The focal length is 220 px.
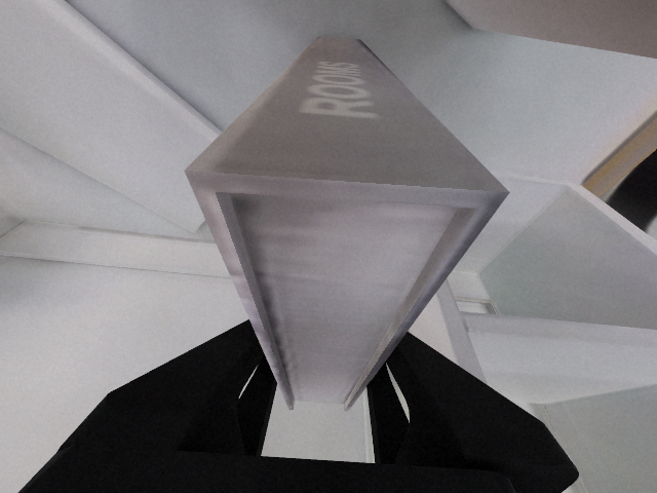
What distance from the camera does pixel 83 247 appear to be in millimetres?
424

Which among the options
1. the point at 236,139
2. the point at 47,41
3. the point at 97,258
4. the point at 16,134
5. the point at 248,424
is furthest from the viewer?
the point at 97,258

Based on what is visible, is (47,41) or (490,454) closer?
(490,454)

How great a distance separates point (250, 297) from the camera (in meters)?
0.04

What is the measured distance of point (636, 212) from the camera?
0.51 meters

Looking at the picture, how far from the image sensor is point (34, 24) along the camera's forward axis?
222 mm

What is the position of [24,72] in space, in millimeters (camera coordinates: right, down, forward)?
(-351, -201, 253)

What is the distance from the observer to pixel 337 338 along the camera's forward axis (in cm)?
6.8

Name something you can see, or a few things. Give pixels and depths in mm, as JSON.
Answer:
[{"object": "grey book", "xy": [311, 201], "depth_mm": 32}]

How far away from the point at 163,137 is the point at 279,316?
1.191ft

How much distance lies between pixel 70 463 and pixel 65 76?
0.42 metres

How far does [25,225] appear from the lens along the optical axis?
17.37 inches

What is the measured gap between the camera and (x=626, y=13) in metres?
0.08

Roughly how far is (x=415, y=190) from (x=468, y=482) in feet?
0.14

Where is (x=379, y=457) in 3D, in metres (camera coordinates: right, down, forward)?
(0.017, 0.072, 0.075)

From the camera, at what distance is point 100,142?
1.014ft

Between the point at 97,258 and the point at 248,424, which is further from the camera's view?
the point at 97,258

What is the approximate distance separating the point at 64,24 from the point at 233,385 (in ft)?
1.29
